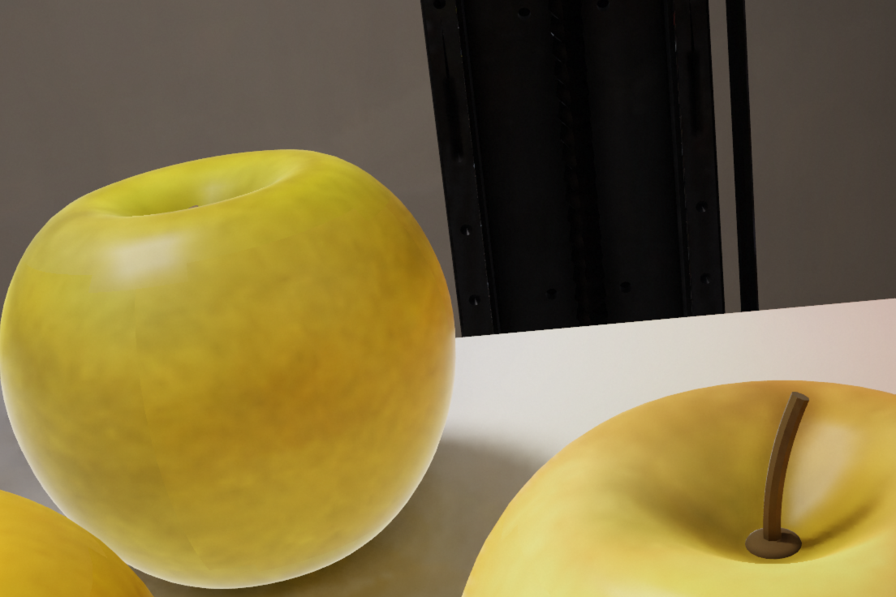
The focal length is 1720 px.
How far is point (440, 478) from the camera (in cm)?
32.7
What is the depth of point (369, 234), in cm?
27.6
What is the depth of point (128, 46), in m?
1.421
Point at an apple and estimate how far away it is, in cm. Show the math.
Location: (264, 319)
Edges: (9, 419), (454, 324)
Apparent size = sqrt((454 - 9)^2 + (419 - 324)^2) = 455 px
True size: about 7.4 cm
Depth = focal length * true size / apparent size = 1720 * 7.4 / 455 = 28.0 cm
